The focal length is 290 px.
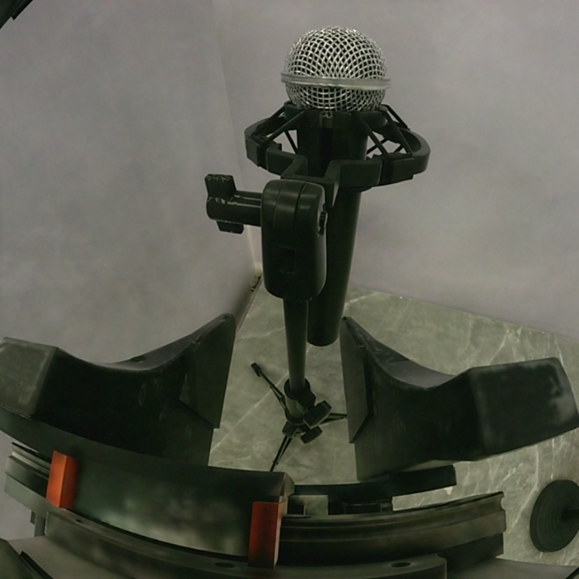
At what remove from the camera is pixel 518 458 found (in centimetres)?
26.5

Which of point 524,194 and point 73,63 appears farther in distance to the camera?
point 524,194

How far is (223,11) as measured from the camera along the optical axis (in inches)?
8.33

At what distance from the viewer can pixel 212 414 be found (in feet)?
0.369

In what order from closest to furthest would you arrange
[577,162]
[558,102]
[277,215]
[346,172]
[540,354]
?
[277,215], [346,172], [558,102], [577,162], [540,354]

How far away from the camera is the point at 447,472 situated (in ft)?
0.208

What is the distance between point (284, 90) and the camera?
0.278 metres

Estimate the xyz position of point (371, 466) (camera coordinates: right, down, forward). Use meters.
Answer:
(0.027, 0.059, 0.083)

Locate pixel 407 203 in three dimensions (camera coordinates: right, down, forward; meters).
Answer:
(0.149, -0.107, 0.339)

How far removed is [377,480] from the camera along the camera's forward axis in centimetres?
7.7

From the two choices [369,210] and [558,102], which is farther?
[369,210]

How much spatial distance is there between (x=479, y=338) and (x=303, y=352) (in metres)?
0.374

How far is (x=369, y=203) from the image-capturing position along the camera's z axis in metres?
0.360

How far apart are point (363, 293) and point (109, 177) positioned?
1.232ft

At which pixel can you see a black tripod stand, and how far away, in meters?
[298, 243], 0.079 meters

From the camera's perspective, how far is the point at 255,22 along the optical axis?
21.9 centimetres

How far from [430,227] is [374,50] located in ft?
0.975

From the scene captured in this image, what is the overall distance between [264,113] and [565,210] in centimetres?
38.9
